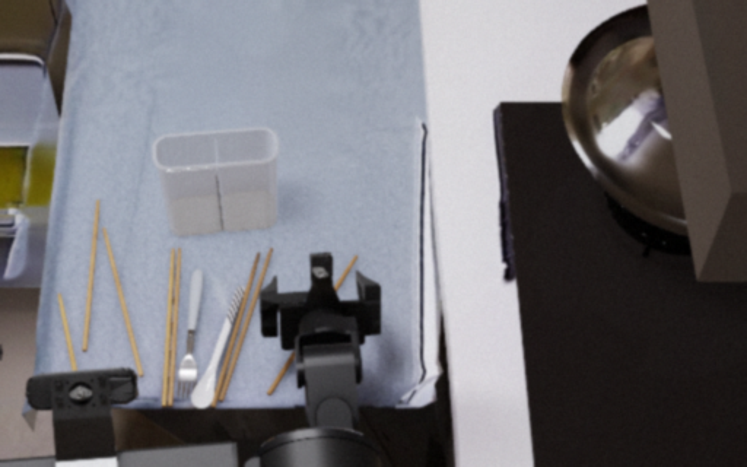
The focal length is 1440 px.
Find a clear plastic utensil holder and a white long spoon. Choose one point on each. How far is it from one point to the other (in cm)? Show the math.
Clear plastic utensil holder: pixel (237, 197), depth ≈ 188.7 cm
White long spoon: pixel (199, 397), depth ≈ 180.1 cm
Difference in the image plane ≈ 25.6 cm
Depth difference = 188.7 - 180.1 = 8.6 cm
Straight-line distance = √(difference in the image plane² + depth difference²) = √(25.6² + 8.6²) = 27.0 cm
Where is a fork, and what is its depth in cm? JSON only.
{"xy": [187, 371], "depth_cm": 182.4}
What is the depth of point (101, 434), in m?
1.25
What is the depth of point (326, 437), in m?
1.27
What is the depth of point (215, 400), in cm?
179.7
